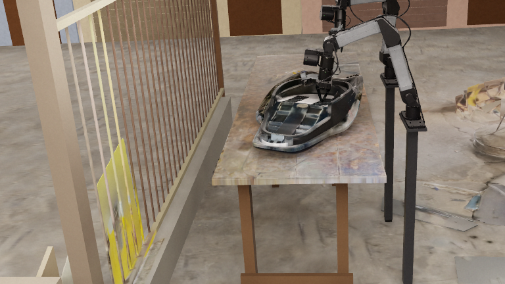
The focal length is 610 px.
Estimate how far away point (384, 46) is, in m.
3.09
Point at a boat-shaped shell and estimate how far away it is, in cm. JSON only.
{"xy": [290, 128], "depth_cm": 244.9}
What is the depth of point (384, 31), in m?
2.45
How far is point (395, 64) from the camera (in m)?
2.51
